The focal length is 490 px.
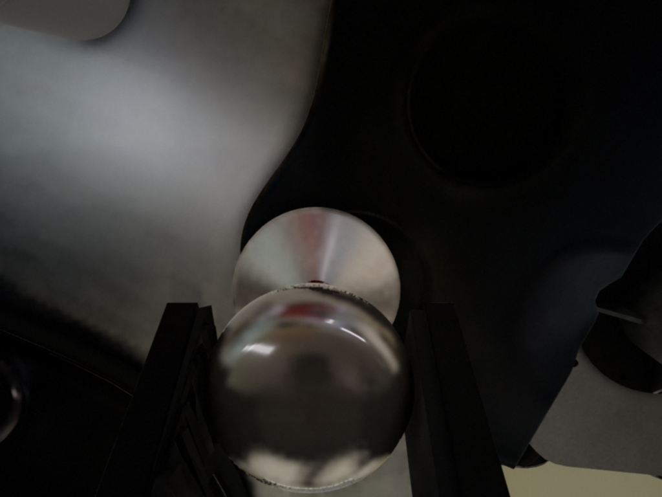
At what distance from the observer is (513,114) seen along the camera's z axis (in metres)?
0.191

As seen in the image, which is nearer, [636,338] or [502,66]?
[502,66]

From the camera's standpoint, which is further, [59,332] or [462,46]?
[59,332]

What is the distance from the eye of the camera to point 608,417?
0.725 meters

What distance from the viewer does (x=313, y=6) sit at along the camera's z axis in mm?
194

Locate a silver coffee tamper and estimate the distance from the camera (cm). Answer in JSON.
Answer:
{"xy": [350, 375], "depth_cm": 9.0}

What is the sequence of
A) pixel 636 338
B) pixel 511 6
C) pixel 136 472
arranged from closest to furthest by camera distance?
pixel 136 472 → pixel 511 6 → pixel 636 338

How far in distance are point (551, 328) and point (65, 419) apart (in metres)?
0.227

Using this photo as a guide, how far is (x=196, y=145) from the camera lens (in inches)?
8.20

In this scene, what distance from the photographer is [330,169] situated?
0.638 feet

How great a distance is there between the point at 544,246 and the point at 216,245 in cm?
13.8

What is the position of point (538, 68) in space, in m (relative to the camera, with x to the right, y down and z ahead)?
(0.079, -0.069, 0.187)

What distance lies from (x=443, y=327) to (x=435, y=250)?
10.1cm

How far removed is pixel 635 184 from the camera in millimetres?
186

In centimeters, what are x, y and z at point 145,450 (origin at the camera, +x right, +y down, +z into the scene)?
(-3.0, 3.3, 8.0)

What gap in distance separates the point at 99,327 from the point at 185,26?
139 mm

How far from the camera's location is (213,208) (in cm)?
21.3

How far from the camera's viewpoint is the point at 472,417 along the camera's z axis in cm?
8.4
